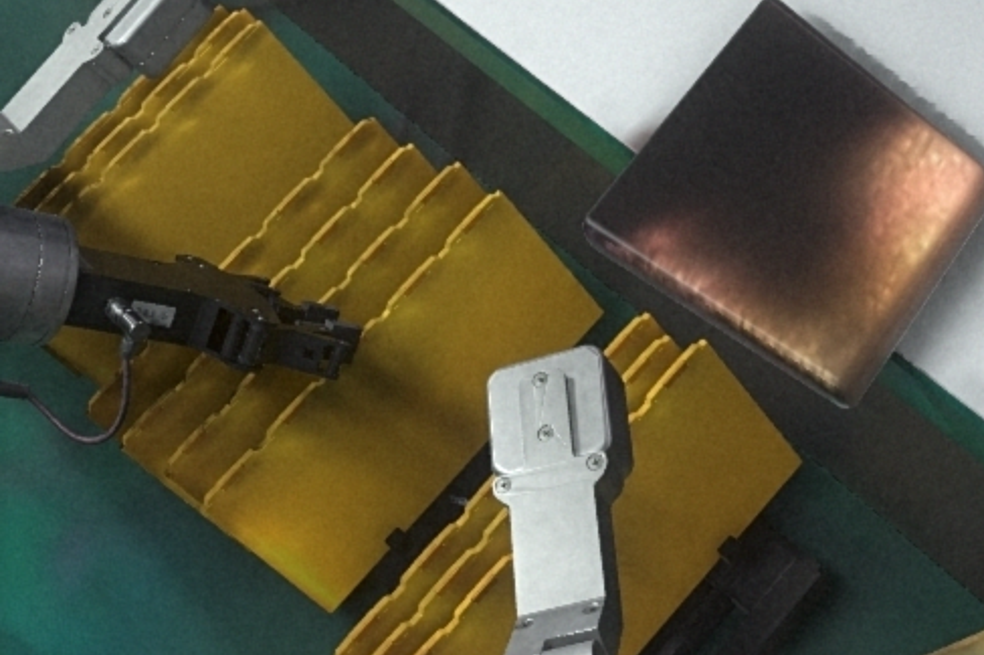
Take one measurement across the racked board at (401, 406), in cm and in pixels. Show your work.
True span ~ 21.7 cm
Opposite edges: (263, 559), (547, 246)
Apparent span = sqrt((547 - 263)**2 + (559 - 246)**2) = 423 px
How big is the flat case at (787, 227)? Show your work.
True span ~ 7.6 cm
Opposite edges: (710, 323), (896, 93)
Apparent span = sqrt((896 - 710)**2 + (323 - 93)**2) = 296 px
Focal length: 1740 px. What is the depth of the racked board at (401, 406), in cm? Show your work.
Distance = focal length * true span / apparent span = 1740 * 21.7 / 423 = 89.3 cm
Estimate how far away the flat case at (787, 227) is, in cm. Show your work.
Distance = focal length * true span / apparent span = 1740 * 7.6 / 296 = 44.7 cm
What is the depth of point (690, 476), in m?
0.836
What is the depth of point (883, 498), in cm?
88.6
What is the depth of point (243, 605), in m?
0.968
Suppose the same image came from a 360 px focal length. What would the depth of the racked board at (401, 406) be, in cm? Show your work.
Distance = focal length * true span / apparent span = 360 * 21.7 / 423 = 18.5 cm
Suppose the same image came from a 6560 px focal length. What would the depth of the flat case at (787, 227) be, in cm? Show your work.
Distance = focal length * true span / apparent span = 6560 * 7.6 / 296 = 168.4 cm
